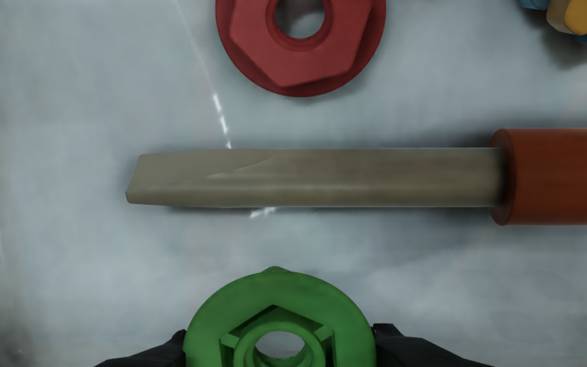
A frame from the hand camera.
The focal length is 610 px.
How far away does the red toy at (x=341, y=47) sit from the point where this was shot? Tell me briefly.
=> About 0.114 meters from the camera.
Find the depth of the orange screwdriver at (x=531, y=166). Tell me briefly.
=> The orange screwdriver at (x=531, y=166) sits about 0.115 meters away.
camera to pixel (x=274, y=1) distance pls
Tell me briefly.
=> It's 0.113 meters away.
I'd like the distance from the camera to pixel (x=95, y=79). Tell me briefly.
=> 0.131 meters or so.
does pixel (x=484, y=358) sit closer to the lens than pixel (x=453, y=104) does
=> nope
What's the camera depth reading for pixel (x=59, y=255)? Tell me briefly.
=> Somewhere near 0.146 meters.
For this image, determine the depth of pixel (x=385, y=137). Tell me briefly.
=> Pixel (x=385, y=137) sits about 0.133 meters away.
